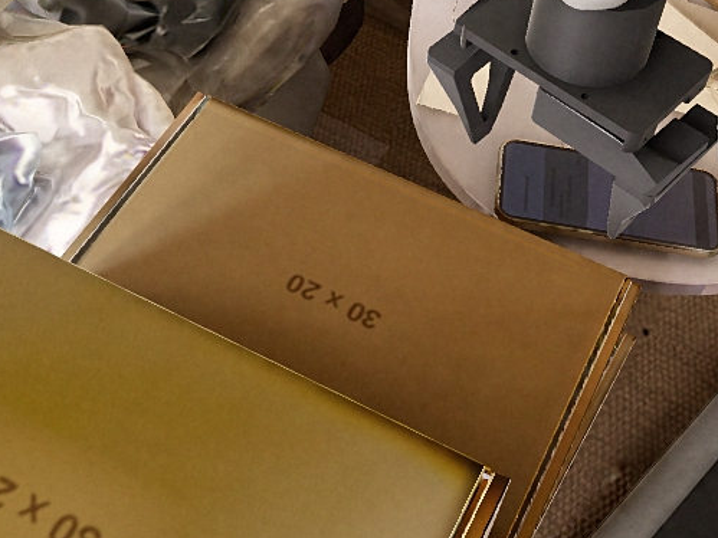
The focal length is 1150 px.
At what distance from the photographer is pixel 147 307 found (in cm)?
47.7

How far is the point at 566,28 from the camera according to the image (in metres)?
0.502

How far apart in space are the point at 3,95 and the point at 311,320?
1.152 ft

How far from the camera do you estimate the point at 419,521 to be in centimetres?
43.0

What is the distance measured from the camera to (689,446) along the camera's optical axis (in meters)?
1.031

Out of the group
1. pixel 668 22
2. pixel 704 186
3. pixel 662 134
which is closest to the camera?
pixel 662 134

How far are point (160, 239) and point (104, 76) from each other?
0.252m

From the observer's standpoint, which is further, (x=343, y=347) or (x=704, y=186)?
(x=704, y=186)

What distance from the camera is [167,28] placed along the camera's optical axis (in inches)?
41.18

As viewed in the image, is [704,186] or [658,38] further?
[704,186]

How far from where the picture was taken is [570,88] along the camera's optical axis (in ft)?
1.712

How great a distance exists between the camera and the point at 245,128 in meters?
0.718

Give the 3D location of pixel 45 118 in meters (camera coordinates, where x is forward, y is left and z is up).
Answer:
(0.846, 0.235, 0.112)

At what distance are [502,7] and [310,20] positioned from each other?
58.6cm

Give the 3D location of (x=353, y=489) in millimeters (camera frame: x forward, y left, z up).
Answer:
(436, 2, -84)

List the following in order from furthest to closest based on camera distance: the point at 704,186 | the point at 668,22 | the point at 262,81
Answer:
the point at 262,81 > the point at 668,22 > the point at 704,186

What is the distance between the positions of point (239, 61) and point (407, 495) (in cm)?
73.1

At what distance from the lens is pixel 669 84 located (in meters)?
0.527

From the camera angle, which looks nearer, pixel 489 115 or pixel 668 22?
pixel 489 115

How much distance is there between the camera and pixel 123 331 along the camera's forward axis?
0.469 metres

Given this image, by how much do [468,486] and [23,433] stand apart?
0.172 metres

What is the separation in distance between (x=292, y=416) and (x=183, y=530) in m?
0.062

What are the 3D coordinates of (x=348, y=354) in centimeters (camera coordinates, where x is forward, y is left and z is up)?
(63.0, 0.6, -4.7)
